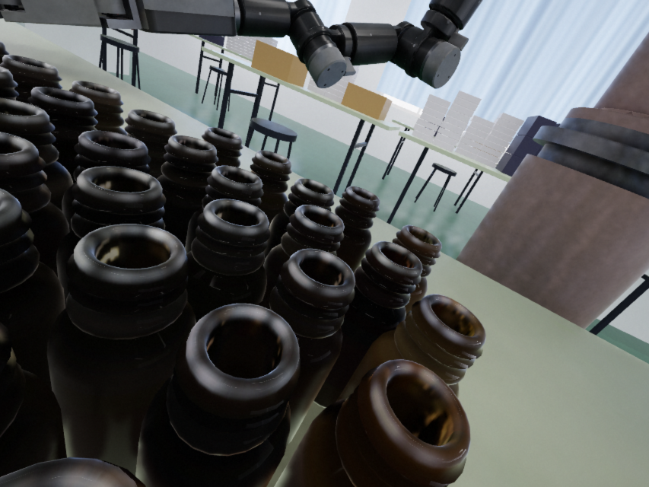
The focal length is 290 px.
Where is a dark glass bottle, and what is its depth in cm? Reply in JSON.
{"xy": [233, 356], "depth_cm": 4.9}
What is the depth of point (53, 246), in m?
0.068
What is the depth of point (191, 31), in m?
0.340
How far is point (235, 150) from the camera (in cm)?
12.4
